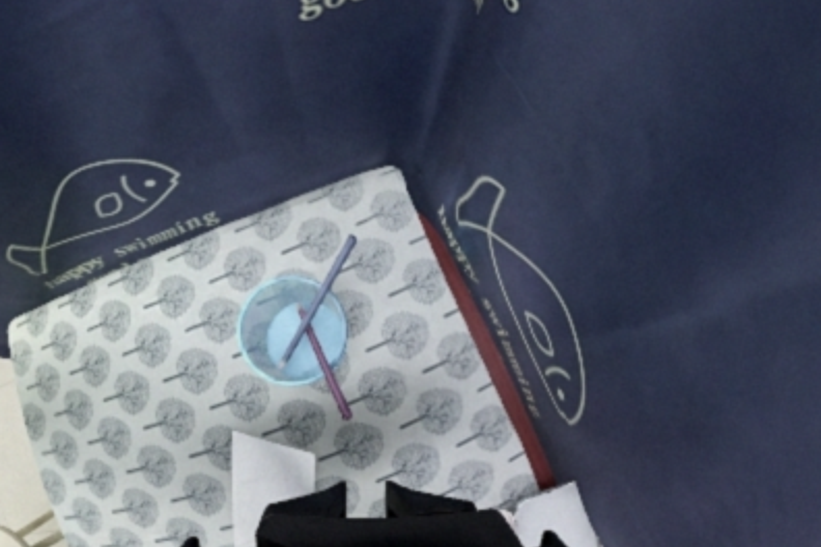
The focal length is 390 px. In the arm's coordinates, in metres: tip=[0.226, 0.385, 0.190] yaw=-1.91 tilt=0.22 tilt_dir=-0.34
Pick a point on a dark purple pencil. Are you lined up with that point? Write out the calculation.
Dark purple pencil: pixel (338, 392)
Where the gripper would land: (360, 431)
Error right in the picture ≈ -0.015 m
Error up in the picture ≈ 0.047 m
Picture right, in the arm's axes = (cos(yaw), sin(yaw)) = (cos(-1.91), sin(-1.91)) = (-0.333, -0.943)
Picture up, in the arm's axes = (-sin(yaw), cos(yaw)) = (0.943, -0.333)
Move = error right × picture right + error up × picture up = -0.015 × (-0.333, -0.943) + 0.047 × (0.943, -0.333) = (0.049, -0.002) m
Goal = tip + move = (0.226, 0.385) + (0.049, -0.002) = (0.275, 0.383) m
Length of the move = √(0.049² + (-0.002)²) = 0.049 m
Lined up (within 0.02 m)? 0.049 ≥ 0.02, so no
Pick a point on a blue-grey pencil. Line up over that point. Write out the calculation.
Blue-grey pencil: pixel (343, 260)
Where the gripper would land: (360, 431)
Error right in the picture ≈ -0.014 m
Error up in the picture ≈ 0.141 m
Picture right, in the arm's axes = (cos(yaw), sin(yaw)) = (cos(-1.91), sin(-1.91)) = (-0.333, -0.943)
Picture up, in the arm's axes = (-sin(yaw), cos(yaw)) = (0.943, -0.333)
Move = error right × picture right + error up × picture up = -0.014 × (-0.333, -0.943) + 0.141 × (0.943, -0.333) = (0.138, -0.034) m
Goal = tip + move = (0.226, 0.385) + (0.138, -0.034) = (0.364, 0.351) m
Length of the move = √(0.138² + (-0.034)²) = 0.142 m
Lined up to begin with (within 0.02 m)? 0.142 ≥ 0.02, so no
